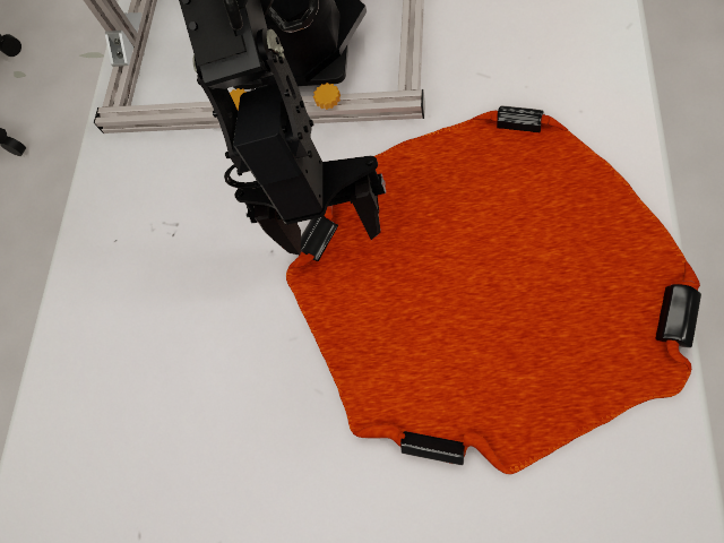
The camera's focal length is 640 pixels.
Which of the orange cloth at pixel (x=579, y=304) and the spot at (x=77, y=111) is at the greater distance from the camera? spot at (x=77, y=111)
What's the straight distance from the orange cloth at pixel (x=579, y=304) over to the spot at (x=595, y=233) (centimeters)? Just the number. 6.6
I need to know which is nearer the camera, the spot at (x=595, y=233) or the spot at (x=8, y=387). spot at (x=595, y=233)
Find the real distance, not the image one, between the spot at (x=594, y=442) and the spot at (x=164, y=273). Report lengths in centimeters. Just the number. 40.1
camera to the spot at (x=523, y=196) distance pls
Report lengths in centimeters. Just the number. 56.6
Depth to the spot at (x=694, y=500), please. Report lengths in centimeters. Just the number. 45.4
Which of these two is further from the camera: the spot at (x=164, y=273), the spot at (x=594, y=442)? spot at (x=164, y=273)
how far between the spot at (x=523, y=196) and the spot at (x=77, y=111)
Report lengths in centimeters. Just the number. 149.6
